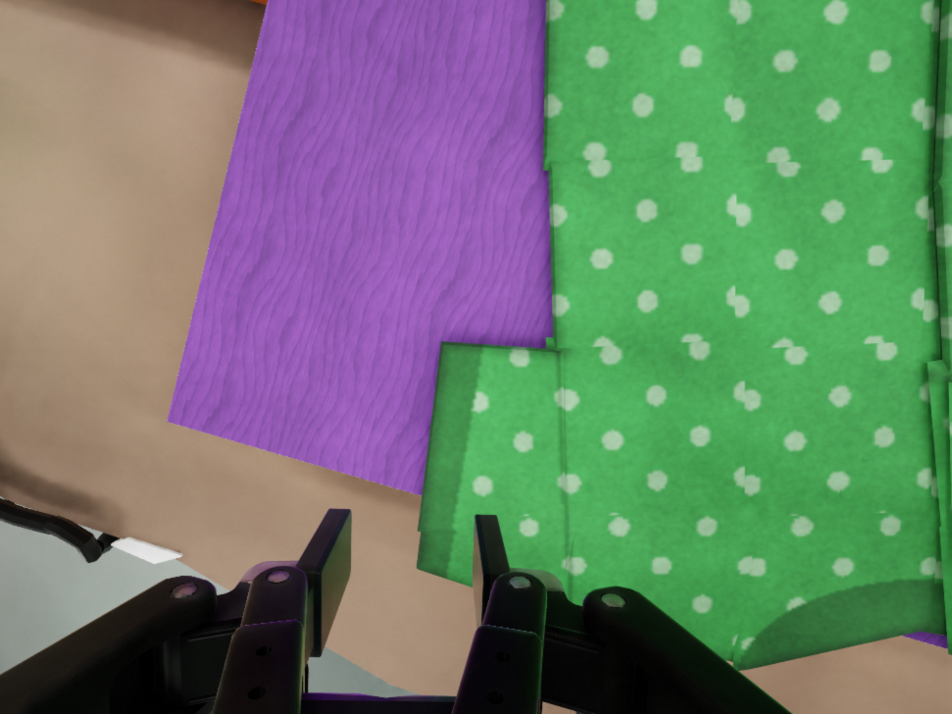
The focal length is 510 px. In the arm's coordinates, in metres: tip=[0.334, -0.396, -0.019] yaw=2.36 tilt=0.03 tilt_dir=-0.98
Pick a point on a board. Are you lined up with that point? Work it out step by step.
Board: at (449, 181)
Spot straight below the gripper: (425, 478)
Error right in the picture: about 0.008 m
Error up in the picture: about 0.124 m
Picture right, in the arm's axes = (cos(yaw), sin(yaw)) = (cos(2.36), sin(2.36)) = (-0.710, 0.704)
Picture up, in the arm's axes = (-sin(yaw), cos(yaw)) = (-0.704, -0.710)
Move = error right * picture right + error up * picture up = 0.008 * (-0.710, 0.704) + 0.124 * (-0.704, -0.710) = (-0.093, -0.082) m
Goal = tip + move = (0.334, -0.396) + (-0.093, -0.082) = (0.241, -0.478) m
Length of the move = sqrt((-0.093)^2 + (-0.082)^2) = 0.124 m
Lined up (within 0.02 m)? 0.124 >= 0.02, so no
